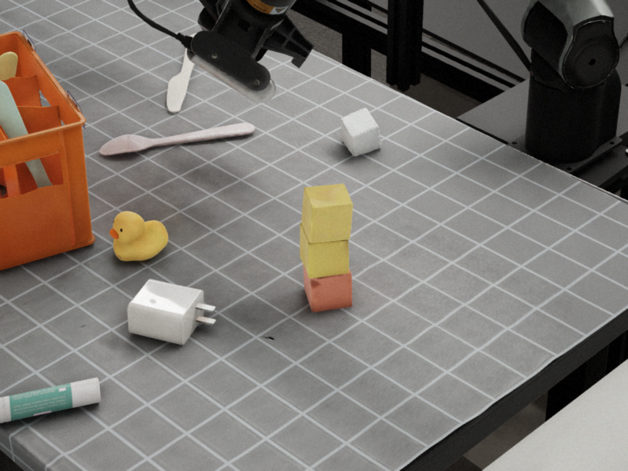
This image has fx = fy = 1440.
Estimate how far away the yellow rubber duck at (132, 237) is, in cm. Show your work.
Actual span ≈ 5.0 cm
Edge pixels: (110, 230), (163, 248)
Span in pixels = √((163 - 110)² + (248 - 230)²) = 56 px
Distance = focal length · actual span / span in pixels = 1440 · 5.0 / 56 = 128.6 cm
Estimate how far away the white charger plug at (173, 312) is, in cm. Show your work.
Actual span ≈ 7.4 cm
Edge pixels: (128, 303), (215, 322)
Span in pixels = √((215 - 128)² + (322 - 303)²) = 89 px
Distance = focal length · actual span / span in pixels = 1440 · 7.4 / 89 = 119.7 cm
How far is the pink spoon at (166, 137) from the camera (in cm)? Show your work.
Actual span ≈ 15.6 cm
Edge pixels: (101, 147), (253, 125)
Span in pixels = √((253 - 101)² + (147 - 125)²) = 154 px
Distance = focal length · actual span / span in pixels = 1440 · 15.6 / 154 = 145.9 cm
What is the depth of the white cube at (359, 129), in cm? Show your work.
Actual span ≈ 4.3 cm
Edge pixels: (353, 112), (367, 152)
Span in pixels = √((367 - 353)² + (152 - 112)²) = 42 px
Distance = focal length · actual span / span in pixels = 1440 · 4.3 / 42 = 147.4 cm
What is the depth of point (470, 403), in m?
1.124
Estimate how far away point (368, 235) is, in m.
1.315
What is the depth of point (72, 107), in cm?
125.6
